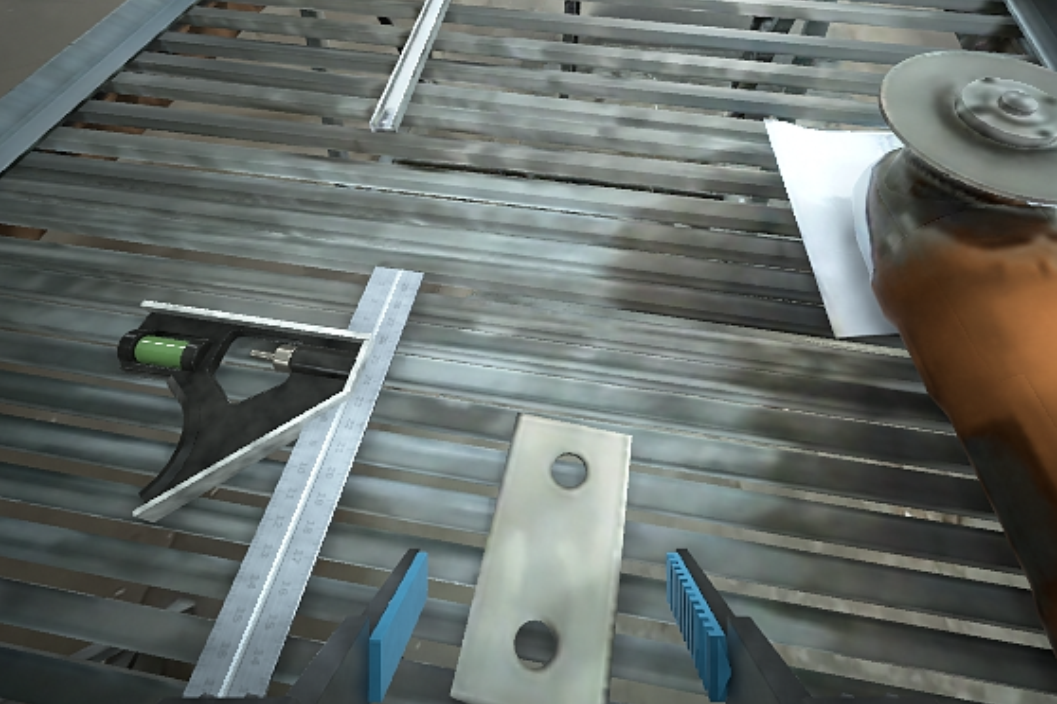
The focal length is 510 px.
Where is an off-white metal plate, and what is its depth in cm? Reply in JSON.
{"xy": [533, 540], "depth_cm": 18.9}
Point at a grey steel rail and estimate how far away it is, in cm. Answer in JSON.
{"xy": [114, 48], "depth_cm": 37.7}
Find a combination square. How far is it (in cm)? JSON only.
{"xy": [334, 402], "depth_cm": 21.1}
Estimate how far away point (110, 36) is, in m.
0.38
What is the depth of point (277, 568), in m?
0.18
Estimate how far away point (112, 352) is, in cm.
23.9
